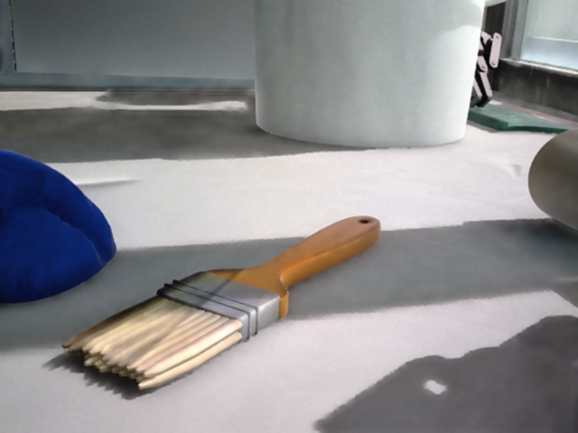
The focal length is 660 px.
How do pixel (59, 271) and the paint brush at (165, 319) compare, which is closer to the camera?
Answer: paint brush at (165, 319)
Work out which of pixel (495, 75) and pixel (359, 21) is closer to the camera.
Answer: pixel (359, 21)
Estimate how far from the lens pixel (362, 101) is. Give it in cm.
Answer: 56.3
If I'm looking through this camera, how far away is pixel (341, 33)? Give it in cm.
Answer: 54.7
i need the depth for pixel (435, 85)
Give it in cm.
Answer: 57.2
Tell me the distance between the camera and pixel (265, 92). Give it in cm.
Answer: 61.6
what is distance between pixel (495, 75) and the paint brush at (165, 319)
Give it in cm.
Answer: 92.6
Give an estimate of the distance between pixel (341, 33) and pixel (359, 21). Give it in cm.
Answer: 1.8
